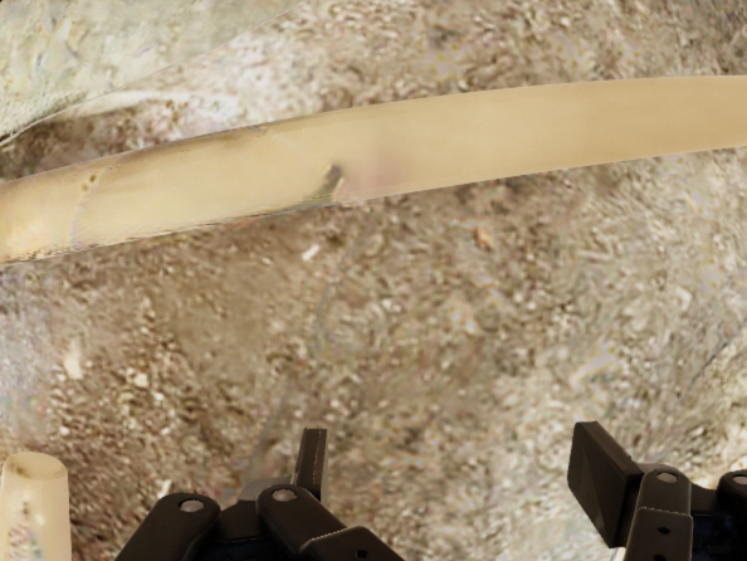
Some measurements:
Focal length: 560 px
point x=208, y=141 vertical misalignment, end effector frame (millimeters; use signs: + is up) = +96
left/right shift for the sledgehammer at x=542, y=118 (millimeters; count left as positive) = -49
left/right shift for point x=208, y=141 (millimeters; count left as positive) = +87
